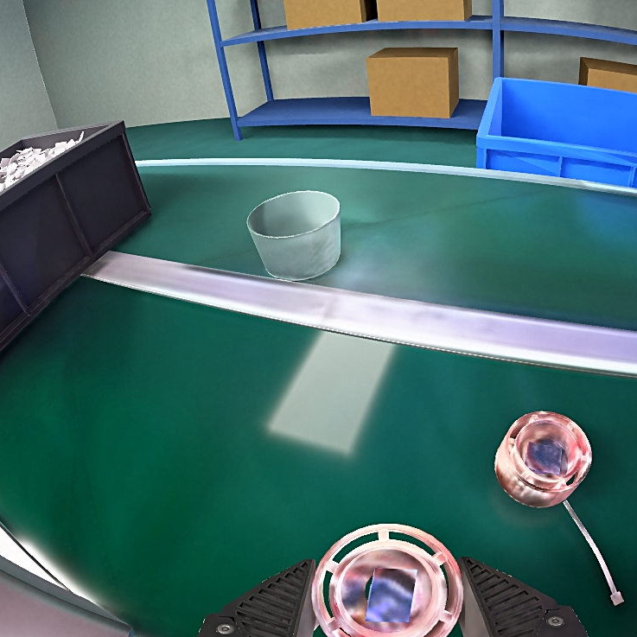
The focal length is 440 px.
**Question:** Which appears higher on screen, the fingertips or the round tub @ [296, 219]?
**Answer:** the round tub @ [296, 219]

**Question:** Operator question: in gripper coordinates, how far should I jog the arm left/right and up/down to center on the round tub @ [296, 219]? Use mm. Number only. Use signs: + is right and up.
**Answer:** [-86, 214]

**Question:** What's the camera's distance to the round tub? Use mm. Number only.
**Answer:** 475

